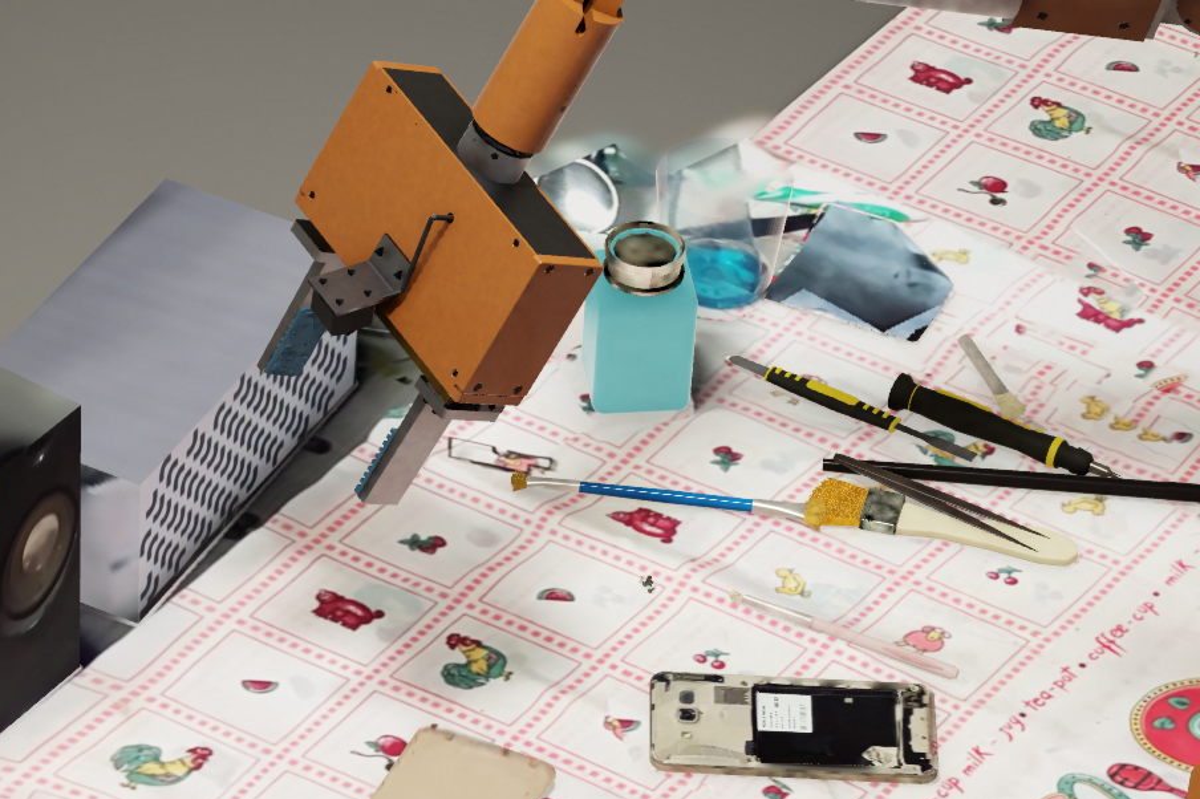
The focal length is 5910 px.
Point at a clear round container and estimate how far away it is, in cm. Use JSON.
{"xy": [728, 236], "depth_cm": 321.6}
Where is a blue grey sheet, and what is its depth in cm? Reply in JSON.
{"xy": [896, 295], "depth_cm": 326.9}
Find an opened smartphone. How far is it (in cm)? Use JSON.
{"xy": [805, 726], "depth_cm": 298.9}
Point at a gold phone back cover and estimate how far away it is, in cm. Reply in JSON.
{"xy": [437, 798], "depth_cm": 294.4}
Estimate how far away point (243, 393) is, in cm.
306.8
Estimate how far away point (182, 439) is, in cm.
301.5
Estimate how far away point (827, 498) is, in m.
3.133
